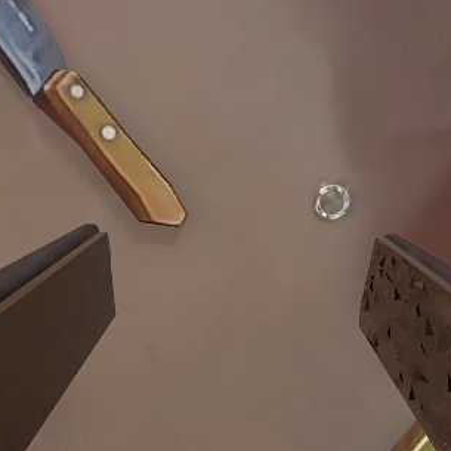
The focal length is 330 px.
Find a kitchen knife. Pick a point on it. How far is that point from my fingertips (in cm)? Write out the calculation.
Where the fingertips would meet: pixel (237, 278), depth ≈ 8.8 cm
Kitchen knife: pixel (110, 147), depth ≈ 20.2 cm
Ahead = object depth − fingertip depth = 20.2 − 8.8 = 11.4 cm
Right of the fingertips ≈ -7.2 cm
Down from the fingertips ≈ -7.2 cm
Total distance = √(ahead² + right² + down²) = √(11.4² + (-7.2)² + (-7.2)²) = 15.3 cm
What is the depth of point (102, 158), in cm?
20.4
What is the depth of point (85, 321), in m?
0.072
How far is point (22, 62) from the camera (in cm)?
20.5
